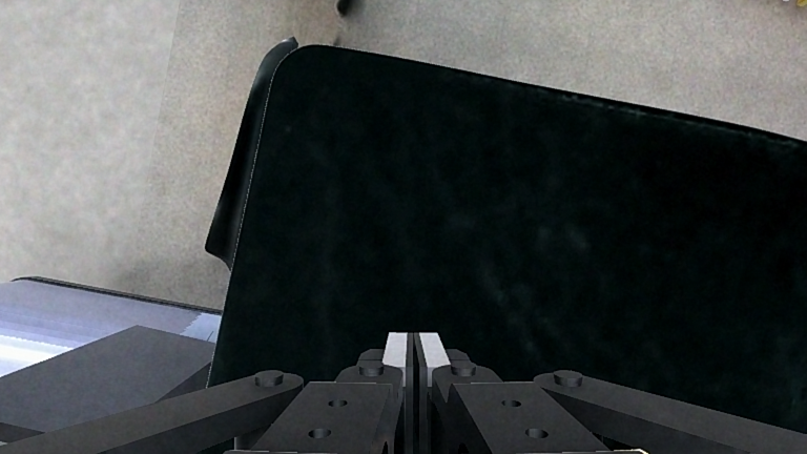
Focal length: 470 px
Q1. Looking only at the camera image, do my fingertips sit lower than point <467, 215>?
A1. Yes

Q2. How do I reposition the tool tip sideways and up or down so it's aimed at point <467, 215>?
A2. 45 mm right, 51 mm up

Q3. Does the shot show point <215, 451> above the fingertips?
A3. No

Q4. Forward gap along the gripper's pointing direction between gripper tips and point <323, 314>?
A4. Approximately 228 mm

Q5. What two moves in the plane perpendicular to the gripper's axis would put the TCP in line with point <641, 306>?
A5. 177 mm right, 17 mm down

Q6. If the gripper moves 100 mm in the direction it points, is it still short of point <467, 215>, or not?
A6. Yes

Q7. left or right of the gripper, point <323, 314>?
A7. Left

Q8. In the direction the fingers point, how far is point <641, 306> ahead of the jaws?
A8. Approximately 230 mm

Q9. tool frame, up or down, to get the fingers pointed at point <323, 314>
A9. Down

